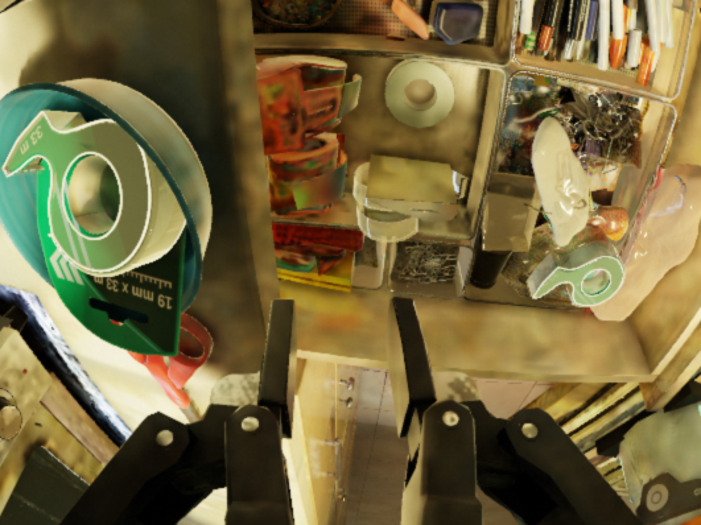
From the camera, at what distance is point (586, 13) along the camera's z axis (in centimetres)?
22.6

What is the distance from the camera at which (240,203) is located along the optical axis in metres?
0.172

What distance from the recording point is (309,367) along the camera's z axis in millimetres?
406

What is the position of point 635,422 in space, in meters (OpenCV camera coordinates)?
(0.389, 0.221, 0.432)

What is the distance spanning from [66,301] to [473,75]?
0.326m

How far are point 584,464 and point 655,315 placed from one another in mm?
352

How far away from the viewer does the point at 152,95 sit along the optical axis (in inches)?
5.58

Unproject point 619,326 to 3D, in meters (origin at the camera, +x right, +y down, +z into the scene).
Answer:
(0.286, 0.071, 0.365)

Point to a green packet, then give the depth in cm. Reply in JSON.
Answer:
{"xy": [111, 248], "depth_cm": 12.8}

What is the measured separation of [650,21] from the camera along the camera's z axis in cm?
20.6

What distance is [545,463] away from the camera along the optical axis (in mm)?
75

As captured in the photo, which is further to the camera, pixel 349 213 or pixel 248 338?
pixel 349 213

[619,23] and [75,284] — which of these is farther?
[619,23]

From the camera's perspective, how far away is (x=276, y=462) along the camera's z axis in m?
0.076

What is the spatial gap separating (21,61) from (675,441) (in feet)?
2.265

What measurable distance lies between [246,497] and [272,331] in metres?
0.047

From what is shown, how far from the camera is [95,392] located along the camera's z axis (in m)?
0.346

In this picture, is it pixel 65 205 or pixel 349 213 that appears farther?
pixel 349 213
